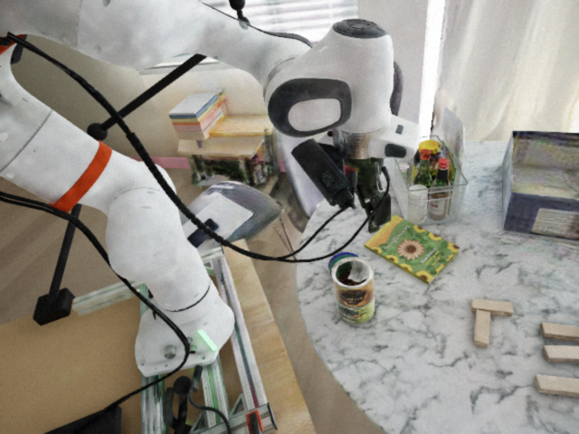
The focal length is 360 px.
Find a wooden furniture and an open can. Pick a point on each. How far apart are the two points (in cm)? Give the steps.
Wooden furniture: at (245, 131), depth ~ 222.8 cm
Open can: at (356, 283), depth ~ 74.8 cm
Offset in the image plane ~ 79.0 cm
Depth offset = 222.8 - 74.8 = 148.0 cm
Straight-line distance = sqrt(offset in the image plane**2 + depth offset**2) = sqrt(79.0**2 + 148.0**2) = 167.8 cm
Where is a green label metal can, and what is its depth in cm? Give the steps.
Location: (344, 313)
Edges: (336, 307), (374, 310)
Size in pixels = sqrt((374 - 336)**2 + (310 - 307)**2) = 38 px
Real size ~ 8.1 cm
Distance = focal length * real size / size in pixels = 360 * 8.1 / 38 = 76.7 cm
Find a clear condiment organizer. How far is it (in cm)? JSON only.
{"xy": [427, 212], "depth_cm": 93.7}
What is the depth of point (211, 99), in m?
2.31
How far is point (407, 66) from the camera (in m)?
1.92
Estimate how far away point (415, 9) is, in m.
1.74
